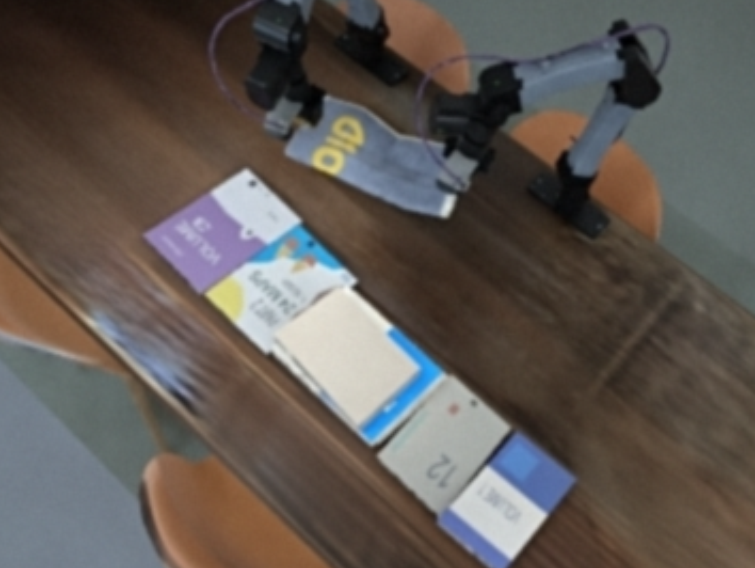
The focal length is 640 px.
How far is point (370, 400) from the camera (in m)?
1.13
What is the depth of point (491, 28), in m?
2.76
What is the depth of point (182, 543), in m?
1.07
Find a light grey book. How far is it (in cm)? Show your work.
Pixel: (444, 460)
Opposite edges: (407, 487), (484, 402)
Apparent size = √((484 − 407)² + (487 − 402)²) = 115 px
Real size ≈ 21.5 cm
Depth = focal length × real size ÷ apparent size = 640 × 21.5 ÷ 115 = 119.7 cm
